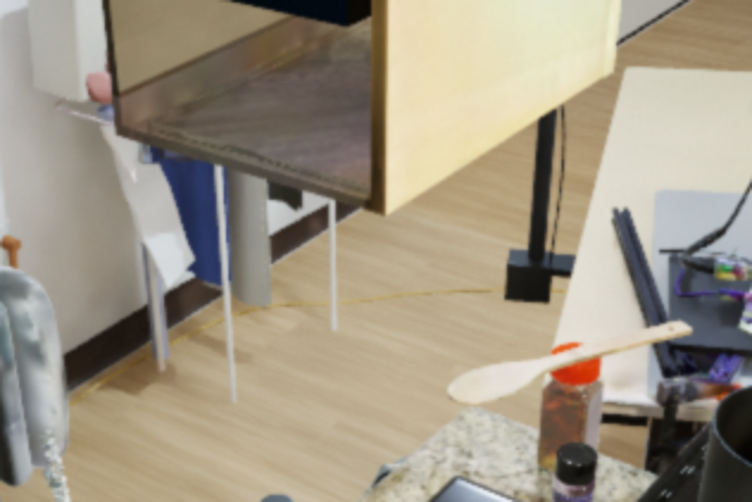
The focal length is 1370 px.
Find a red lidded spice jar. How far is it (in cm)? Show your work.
Position in the image: (579, 419)
Edges: (540, 419), (599, 423)
Size in pixels = √((599 - 540)² + (423 - 419)²) = 59 px
True size ≈ 6.7 cm
Depth = focal length · true size / size in pixels = 1370 · 6.7 / 59 = 155.6 cm
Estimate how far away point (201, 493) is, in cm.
298.5
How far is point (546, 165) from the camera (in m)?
2.063
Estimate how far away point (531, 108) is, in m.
0.965
